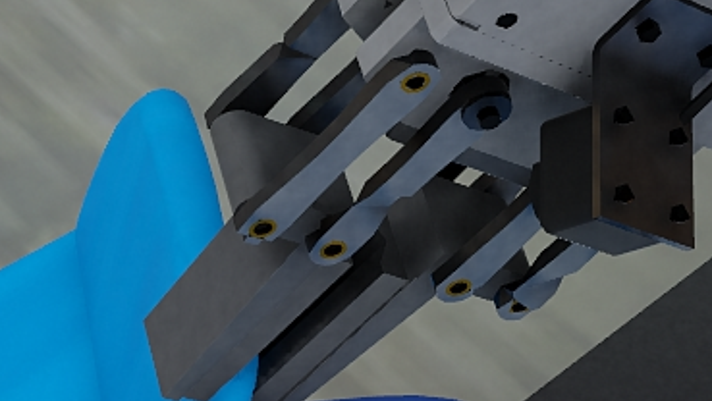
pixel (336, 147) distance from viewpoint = 46 cm
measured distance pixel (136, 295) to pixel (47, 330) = 6 cm
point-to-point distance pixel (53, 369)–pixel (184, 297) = 14 cm
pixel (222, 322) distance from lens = 51 cm
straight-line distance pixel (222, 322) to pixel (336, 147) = 7 cm
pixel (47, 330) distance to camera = 66 cm
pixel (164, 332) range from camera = 53 cm
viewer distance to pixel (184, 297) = 53 cm
